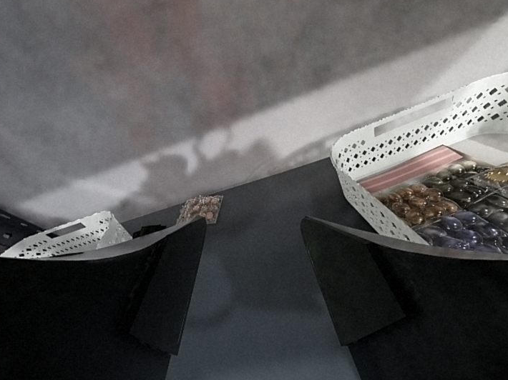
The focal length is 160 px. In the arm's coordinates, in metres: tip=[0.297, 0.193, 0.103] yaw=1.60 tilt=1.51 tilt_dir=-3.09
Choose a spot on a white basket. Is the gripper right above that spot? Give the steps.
White basket: pixel (501, 138)
Going straight down, the gripper lands at: (281, 272)
Error right in the picture ≈ 0.302 m
Error up in the picture ≈ 0.127 m
Picture right, in the arm's axes = (cos(yaw), sin(yaw)) = (cos(1.60), sin(1.60)) = (-0.029, 1.000)
Picture up, in the arm's axes = (-sin(yaw), cos(yaw)) = (-1.000, -0.029)
Move = error right · picture right + error up · picture up = 0.302 · (-0.029, 1.000) + 0.127 · (-1.000, -0.029) = (-0.136, 0.298) m
Target = tip + move = (0.297, 0.193) + (-0.136, 0.298) = (0.161, 0.491) m
Distance to move = √((-0.136)² + 0.298²) = 0.328 m
Lined up (within 0.02 m)? 0.328 ≥ 0.02, so no
